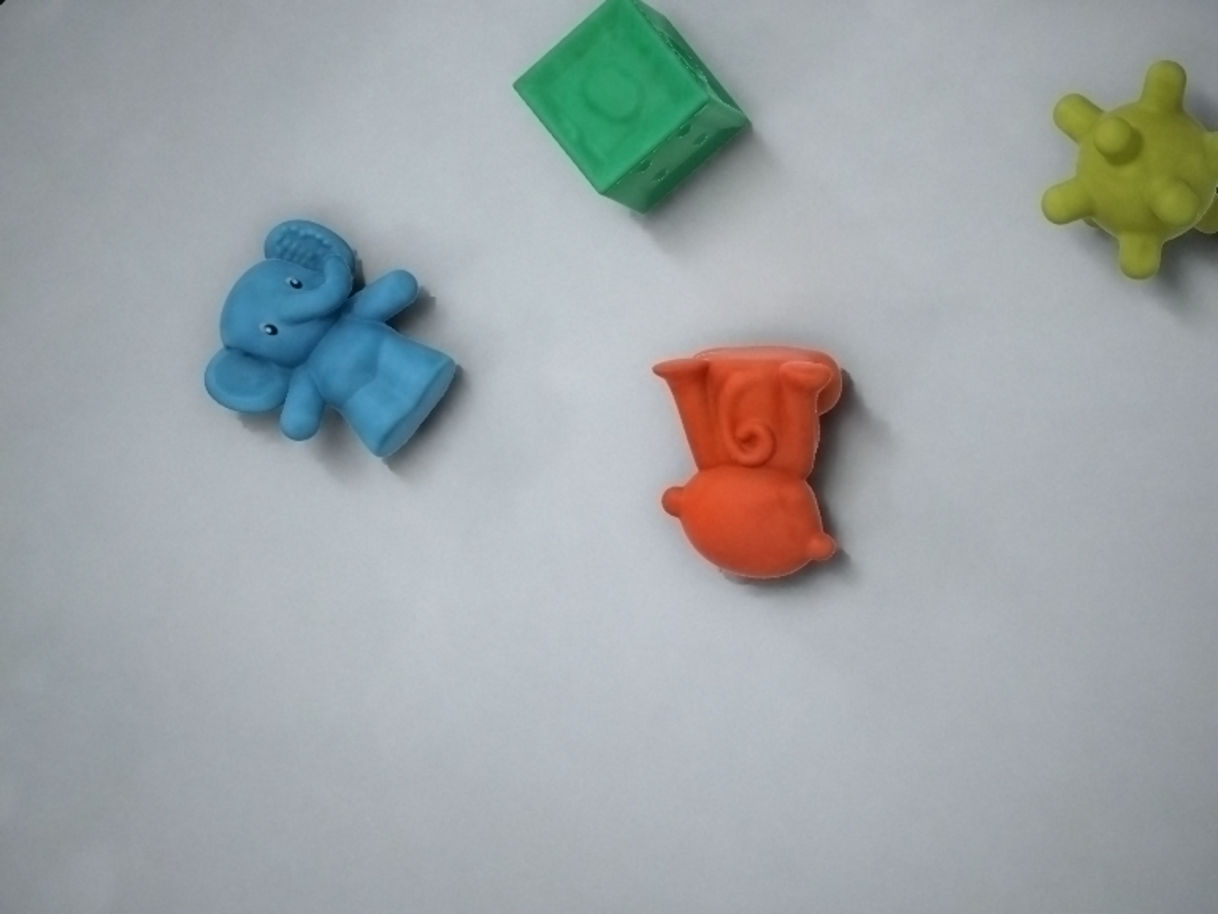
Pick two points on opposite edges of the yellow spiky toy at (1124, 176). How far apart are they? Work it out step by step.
Physical size ~ 6.3 cm
Edges: (1047, 218), (1209, 131)
Size in pixels = sqrt((1209 - 1047)**2 + (218 - 131)**2) = 184 px
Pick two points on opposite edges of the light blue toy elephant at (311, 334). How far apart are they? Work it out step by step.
Physical size ~ 8.9 cm
Edges: (228, 293), (438, 398)
Size in pixels = sqrt((438 - 228)**2 + (398 - 293)**2) = 235 px
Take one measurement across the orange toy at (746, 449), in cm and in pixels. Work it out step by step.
Physical size ~ 8.3 cm
Edges: (746, 345), (746, 576)
Size in pixels = 576 - 345 = 231 px
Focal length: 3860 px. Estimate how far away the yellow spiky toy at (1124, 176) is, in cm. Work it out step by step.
Distance from the camera = focal length * physical size / size in pixels = 3860 * 6.3 / 184 = 132.2 cm
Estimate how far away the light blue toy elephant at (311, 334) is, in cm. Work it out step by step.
Distance from the camera = focal length * physical size / size in pixels = 3860 * 8.9 / 235 = 146.2 cm
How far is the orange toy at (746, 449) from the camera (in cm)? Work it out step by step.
Distance from the camera = focal length * physical size / size in pixels = 3860 * 8.3 / 231 = 138.7 cm
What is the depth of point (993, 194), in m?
1.393
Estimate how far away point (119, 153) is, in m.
1.501
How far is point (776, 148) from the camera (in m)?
1.420
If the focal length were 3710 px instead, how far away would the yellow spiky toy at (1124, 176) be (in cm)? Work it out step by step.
Distance from the camera = focal length * physical size / size in pixels = 3710 * 6.3 / 184 = 127.0 cm
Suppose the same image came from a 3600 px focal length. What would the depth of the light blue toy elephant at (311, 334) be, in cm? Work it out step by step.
Distance from the camera = focal length * physical size / size in pixels = 3600 * 8.9 / 235 = 136.3 cm
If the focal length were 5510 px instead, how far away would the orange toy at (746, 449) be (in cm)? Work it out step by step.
Distance from the camera = focal length * physical size / size in pixels = 5510 * 8.3 / 231 = 198.0 cm
